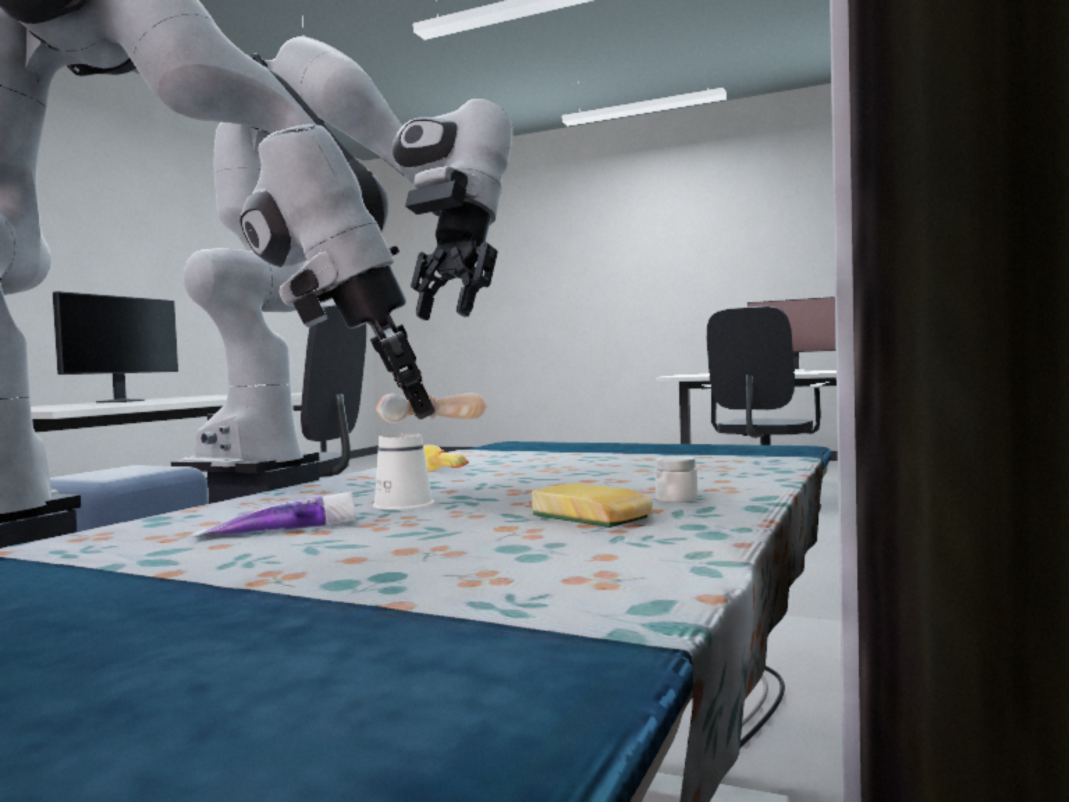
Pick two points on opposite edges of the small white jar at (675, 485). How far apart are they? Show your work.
Real size ≈ 4.9 cm
Edge pixels: (655, 485), (697, 485)
Size in pixels = 697 − 655 = 42 px
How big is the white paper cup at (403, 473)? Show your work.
Real size ≈ 9.0 cm
Edge pixels: (403, 434), (403, 509)
Size in pixels = 509 − 434 = 75 px
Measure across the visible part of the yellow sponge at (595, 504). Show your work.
Real size ≈ 13.2 cm
Edge pixels: (532, 498), (651, 511)
Size in pixels = √((651 − 532)² + (511 − 498)²) = 120 px
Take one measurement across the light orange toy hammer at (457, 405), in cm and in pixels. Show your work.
Real size ≈ 6.3 cm
Edge pixels: (433, 405), (486, 405)
Size in pixels = 486 − 433 = 53 px
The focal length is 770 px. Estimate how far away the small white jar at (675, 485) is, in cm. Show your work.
Distance from the camera = focal length × real size / size in pixels = 770 × 4.9 / 42 = 89.8 cm
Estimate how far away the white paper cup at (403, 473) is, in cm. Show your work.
Distance from the camera = focal length × real size / size in pixels = 770 × 9.0 / 75 = 92.4 cm
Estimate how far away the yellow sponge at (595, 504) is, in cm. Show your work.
Distance from the camera = focal length × real size / size in pixels = 770 × 13.2 / 120 = 84.7 cm
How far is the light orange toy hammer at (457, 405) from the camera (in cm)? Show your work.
Distance from the camera = focal length × real size / size in pixels = 770 × 6.3 / 53 = 91.5 cm
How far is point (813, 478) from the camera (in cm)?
111.6
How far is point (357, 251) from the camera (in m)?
0.832
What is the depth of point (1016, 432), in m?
0.393
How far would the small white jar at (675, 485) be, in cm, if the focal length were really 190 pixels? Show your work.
Distance from the camera = focal length × real size / size in pixels = 190 × 4.9 / 42 = 22.2 cm
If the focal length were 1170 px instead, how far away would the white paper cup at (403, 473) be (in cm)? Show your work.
Distance from the camera = focal length × real size / size in pixels = 1170 × 9.0 / 75 = 140.4 cm
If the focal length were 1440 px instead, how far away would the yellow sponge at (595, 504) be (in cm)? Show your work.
Distance from the camera = focal length × real size / size in pixels = 1440 × 13.2 / 120 = 158.4 cm
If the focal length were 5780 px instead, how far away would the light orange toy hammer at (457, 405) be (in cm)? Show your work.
Distance from the camera = focal length × real size / size in pixels = 5780 × 6.3 / 53 = 687.1 cm
